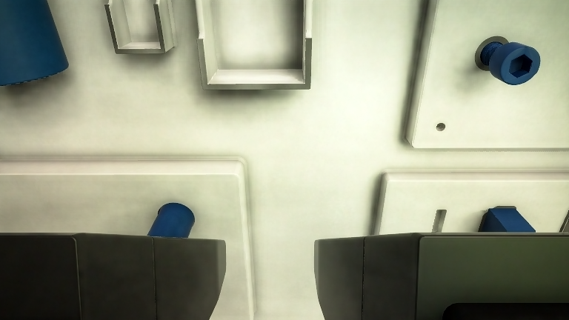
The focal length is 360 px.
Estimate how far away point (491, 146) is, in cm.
15.1
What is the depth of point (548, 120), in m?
0.145
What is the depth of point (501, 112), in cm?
14.4
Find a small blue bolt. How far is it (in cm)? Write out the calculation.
Location: (505, 67)
Endpoints: (480, 52), (537, 71)
Apparent size = sqrt((537 - 480)**2 + (71 - 52)**2) = 60 px
Real size ~ 2.1 cm
Distance = focal length * real size / apparent size = 360 * 2.1 / 60 = 12.6 cm
